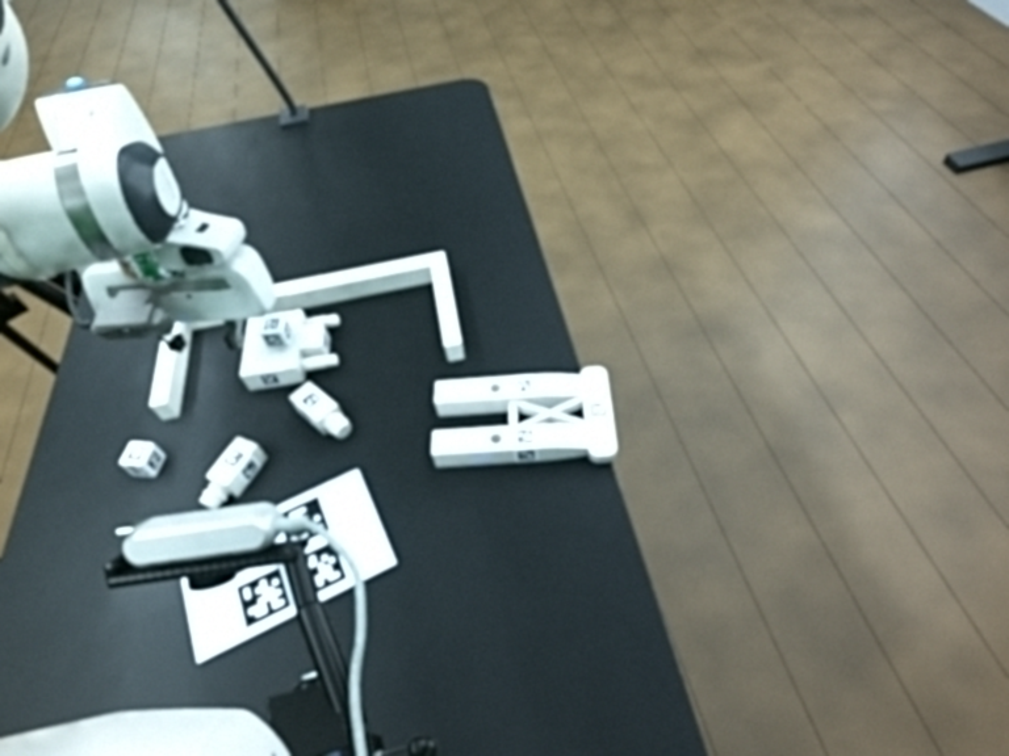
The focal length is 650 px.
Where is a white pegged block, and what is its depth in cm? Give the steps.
Location: (312, 332)
Edge pixels: (243, 355), (328, 341)
Apparent size = √((328 - 243)² + (355 - 341)²) = 86 px
Actual size ≈ 10.8 cm
Depth = focal length × actual size / apparent size = 650 × 10.8 / 86 = 81.6 cm
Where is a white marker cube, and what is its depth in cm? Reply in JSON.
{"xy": [149, 462], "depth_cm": 76.0}
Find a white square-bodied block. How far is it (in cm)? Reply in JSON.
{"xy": [245, 457], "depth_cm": 74.1}
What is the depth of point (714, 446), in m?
1.550
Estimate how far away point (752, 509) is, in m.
1.447
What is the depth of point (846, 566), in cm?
135.4
